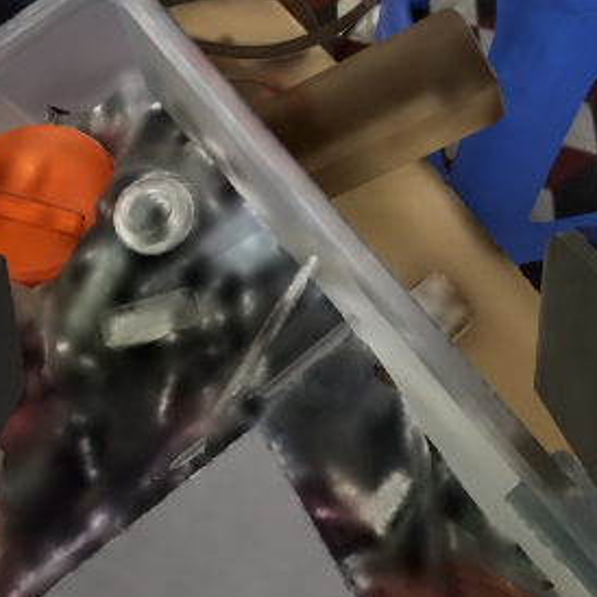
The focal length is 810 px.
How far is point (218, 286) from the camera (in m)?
0.122
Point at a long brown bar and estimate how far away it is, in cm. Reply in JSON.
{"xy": [325, 118], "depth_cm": 18.8}
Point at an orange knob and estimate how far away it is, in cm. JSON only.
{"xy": [14, 212], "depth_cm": 13.1}
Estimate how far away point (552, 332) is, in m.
0.073
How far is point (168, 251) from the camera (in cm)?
12.5
